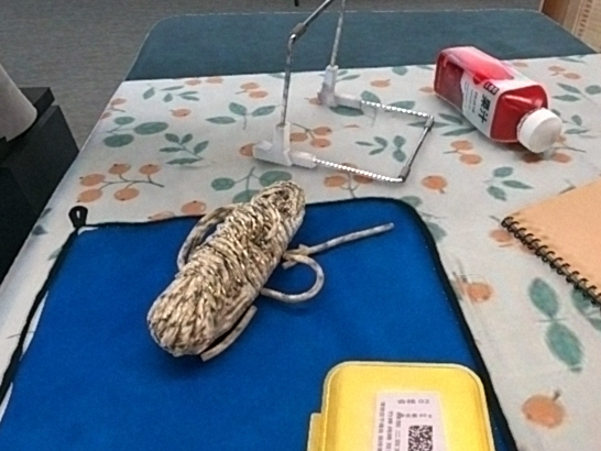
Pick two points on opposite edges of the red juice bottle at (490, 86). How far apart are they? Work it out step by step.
True size: about 7.2 cm
Endpoints: (470, 120), (504, 63)
Apparent size = sqrt((504 - 470)^2 + (120 - 63)^2) = 66 px
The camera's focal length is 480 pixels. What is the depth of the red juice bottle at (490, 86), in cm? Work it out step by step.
Distance = focal length * true size / apparent size = 480 * 7.2 / 66 = 52.4 cm
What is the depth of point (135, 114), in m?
0.559
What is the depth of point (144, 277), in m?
0.360
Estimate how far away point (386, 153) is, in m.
0.506
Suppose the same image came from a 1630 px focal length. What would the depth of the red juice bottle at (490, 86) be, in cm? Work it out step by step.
Distance = focal length * true size / apparent size = 1630 * 7.2 / 66 = 177.8 cm
